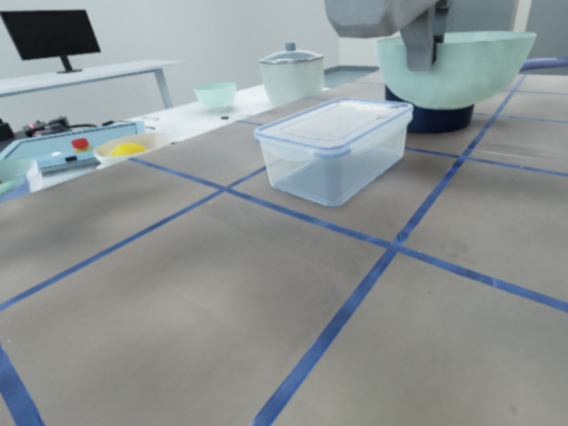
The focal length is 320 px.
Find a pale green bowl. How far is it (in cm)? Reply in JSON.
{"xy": [223, 92], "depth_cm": 112.8}
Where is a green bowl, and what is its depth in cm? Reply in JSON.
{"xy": [484, 53], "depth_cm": 23.2}
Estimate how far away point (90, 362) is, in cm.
20.9
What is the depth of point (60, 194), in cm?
43.3
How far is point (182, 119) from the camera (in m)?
1.07
